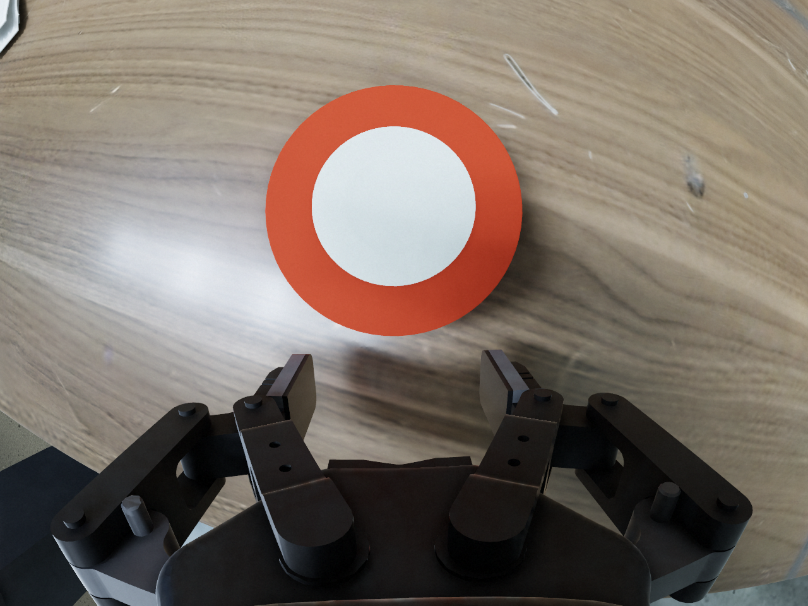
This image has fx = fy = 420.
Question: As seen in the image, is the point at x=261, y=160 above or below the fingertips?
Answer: In the image, the point at x=261, y=160 is above the fingertips.

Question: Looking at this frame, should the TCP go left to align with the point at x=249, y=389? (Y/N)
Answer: Y

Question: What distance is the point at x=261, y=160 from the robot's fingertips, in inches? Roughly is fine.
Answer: I'd put it at 5 inches.

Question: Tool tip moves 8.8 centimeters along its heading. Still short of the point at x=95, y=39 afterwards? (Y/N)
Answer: N

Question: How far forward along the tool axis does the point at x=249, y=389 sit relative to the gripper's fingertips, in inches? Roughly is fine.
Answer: Approximately 1 inch.

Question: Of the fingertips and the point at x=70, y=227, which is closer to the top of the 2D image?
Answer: The point at x=70, y=227 is closer to the top edge than the fingertips.

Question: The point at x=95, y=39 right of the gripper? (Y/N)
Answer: N

